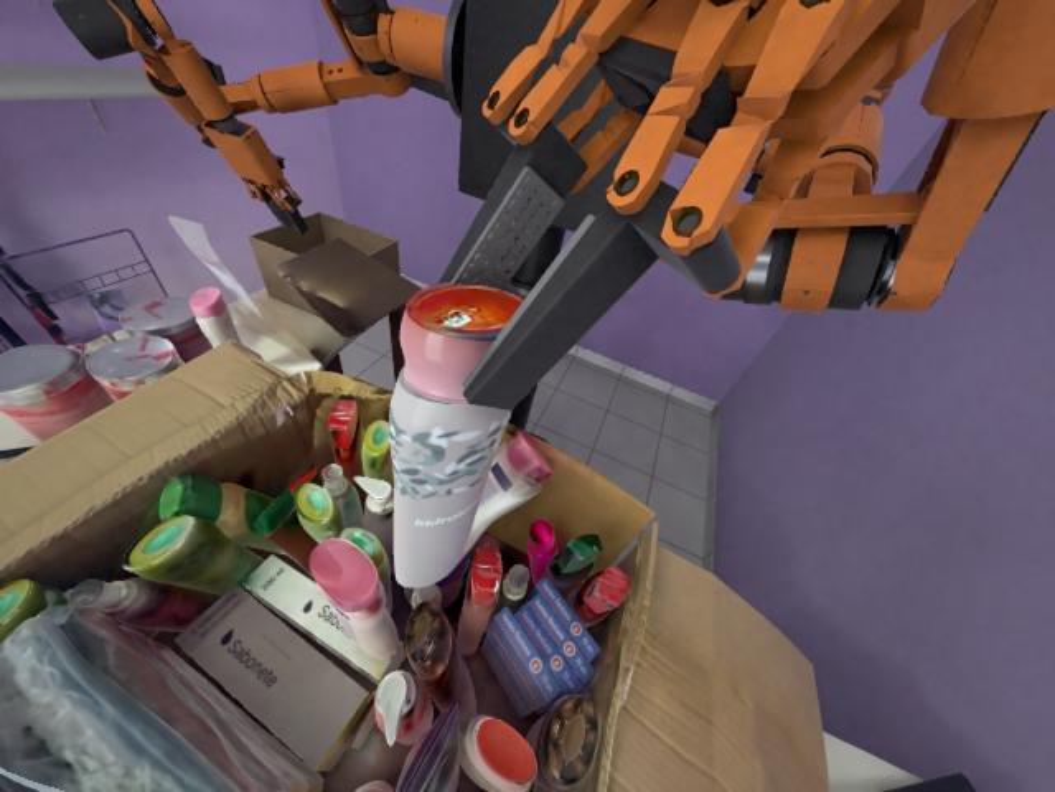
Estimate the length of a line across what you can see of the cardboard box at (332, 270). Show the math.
Real size: about 30.3 cm
Edge pixels: (276, 299), (396, 239)
Size in the image = sqrt((396 - 276)^2 + (299 - 239)^2) = 134 px
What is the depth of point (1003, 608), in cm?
61.9
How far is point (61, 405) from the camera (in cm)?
49.4
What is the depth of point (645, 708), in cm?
29.2
